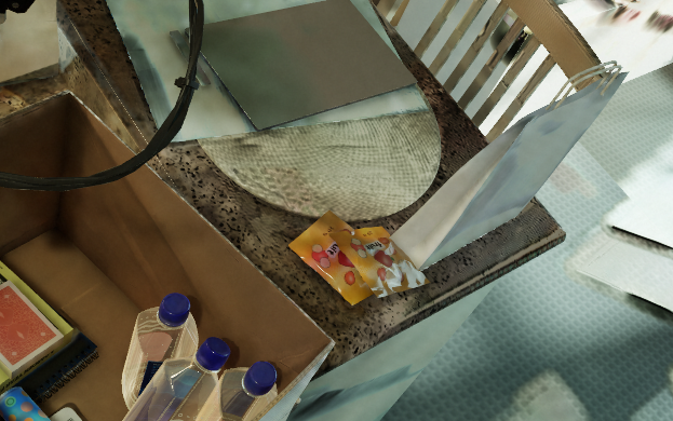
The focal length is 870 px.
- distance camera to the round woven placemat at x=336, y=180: 116.9 centimeters
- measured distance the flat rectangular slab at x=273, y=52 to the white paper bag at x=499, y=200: 40.6 centimeters
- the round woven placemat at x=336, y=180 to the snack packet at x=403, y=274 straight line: 16.6 centimeters
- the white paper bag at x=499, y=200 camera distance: 108.4 centimeters
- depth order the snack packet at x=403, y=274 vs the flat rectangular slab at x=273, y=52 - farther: the flat rectangular slab
